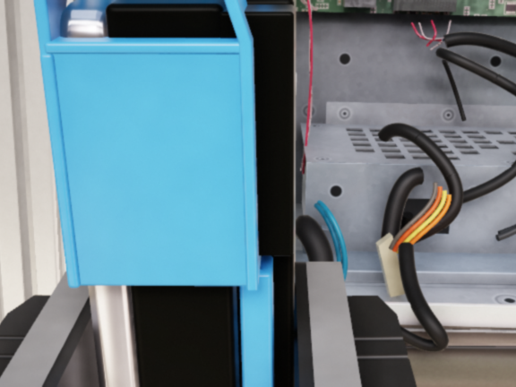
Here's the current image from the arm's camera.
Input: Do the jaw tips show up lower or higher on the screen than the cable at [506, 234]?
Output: lower
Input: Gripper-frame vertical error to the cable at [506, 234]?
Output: down: 8.4 cm
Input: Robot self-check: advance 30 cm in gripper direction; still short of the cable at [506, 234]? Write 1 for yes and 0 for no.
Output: 0
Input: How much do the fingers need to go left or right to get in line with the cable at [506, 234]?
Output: right: 10.9 cm
